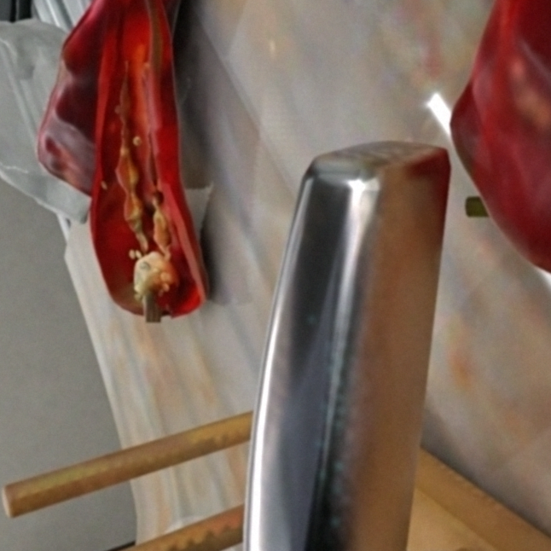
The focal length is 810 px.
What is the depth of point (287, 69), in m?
0.264
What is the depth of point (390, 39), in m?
0.217
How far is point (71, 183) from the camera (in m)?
0.367
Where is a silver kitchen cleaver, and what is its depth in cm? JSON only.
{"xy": [369, 386], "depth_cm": 10.6}
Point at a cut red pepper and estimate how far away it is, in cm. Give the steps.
Position in the image: (130, 257)
Endpoints: (111, 6), (159, 323)
Size in pixels = √((159 - 111)² + (323 - 6)²) = 321 px
True size ≈ 13.0 cm
Depth = focal length × true size / size in pixels = 810 × 13.0 / 321 = 32.8 cm
